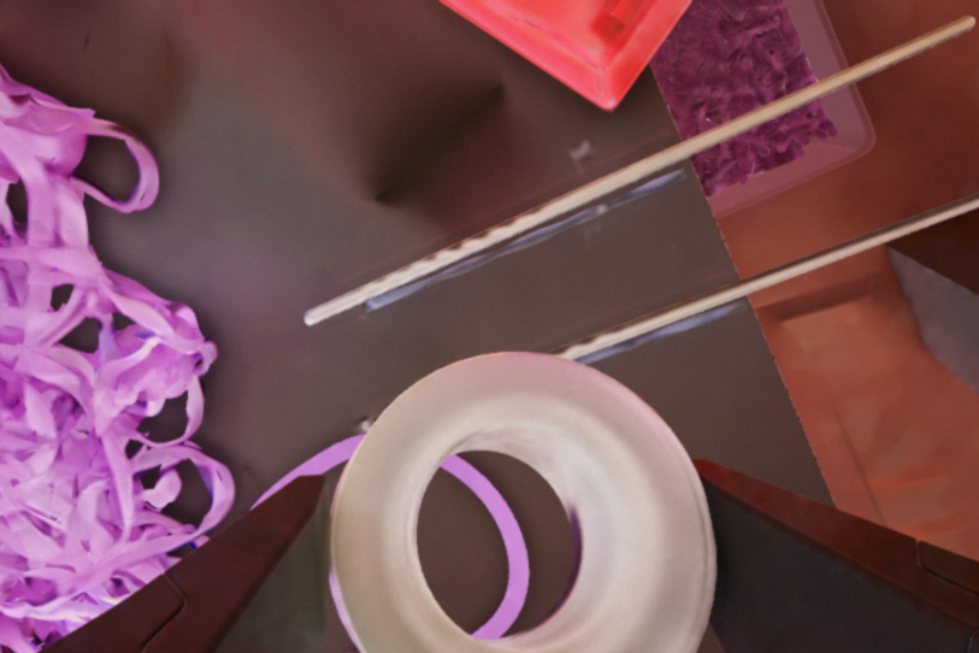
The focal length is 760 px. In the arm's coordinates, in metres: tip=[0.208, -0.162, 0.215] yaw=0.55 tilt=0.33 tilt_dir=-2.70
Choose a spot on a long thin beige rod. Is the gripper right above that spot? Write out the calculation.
Long thin beige rod: at (682, 149)
Where the gripper would land: (590, 286)
Error right in the image ≈ 0.026 m
Error up in the image ≈ 0.045 m
Image right, in the arm's axes = (cos(yaw), sin(yaw)) = (cos(0.55), sin(0.55)) = (0.853, 0.523)
Image up, in the arm's axes = (-sin(yaw), cos(yaw)) = (-0.523, 0.853)
Move = error right * image right + error up * image up = 0.026 * (0.853, 0.523) + 0.045 * (-0.523, 0.853) = (-0.001, 0.052) m
Goal = tip + move = (0.208, -0.162) + (-0.001, 0.052) = (0.207, -0.110) m
Distance to move = sqrt((-0.001)^2 + 0.052^2) = 0.052 m
Lined up (within 0.02 m)? 0.052 >= 0.02, so no
